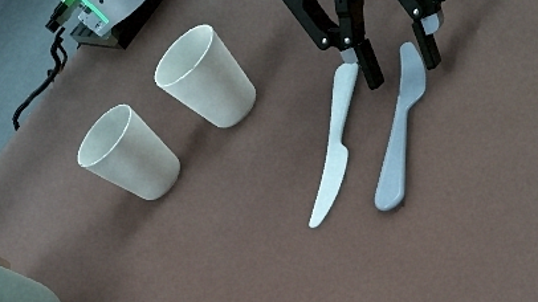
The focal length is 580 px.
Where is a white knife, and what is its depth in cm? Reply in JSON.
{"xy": [338, 155], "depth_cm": 47.5}
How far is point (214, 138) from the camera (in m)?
0.616
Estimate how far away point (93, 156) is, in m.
0.608
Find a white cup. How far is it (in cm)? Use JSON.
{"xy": [196, 73], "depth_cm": 54.0}
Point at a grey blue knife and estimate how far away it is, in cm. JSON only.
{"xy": [408, 88], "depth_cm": 46.6}
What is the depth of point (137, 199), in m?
0.649
